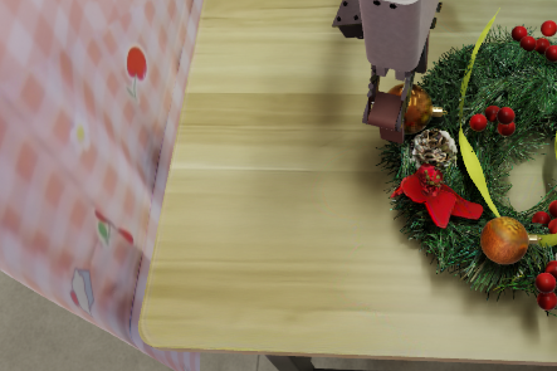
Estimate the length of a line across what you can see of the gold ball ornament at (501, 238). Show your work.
Real span ~ 3.7 cm
Edge pixels: (484, 226), (524, 254)
Apparent span = sqrt((524 - 484)**2 + (254 - 226)**2) = 49 px
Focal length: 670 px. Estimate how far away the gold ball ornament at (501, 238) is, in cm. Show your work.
Depth = focal length * real span / apparent span = 670 * 3.7 / 49 = 50.6 cm
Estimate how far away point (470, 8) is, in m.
0.774
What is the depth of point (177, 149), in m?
0.709
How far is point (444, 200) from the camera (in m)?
0.587
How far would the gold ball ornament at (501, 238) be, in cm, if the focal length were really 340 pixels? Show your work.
Depth = focal length * real span / apparent span = 340 * 3.7 / 49 = 25.7 cm
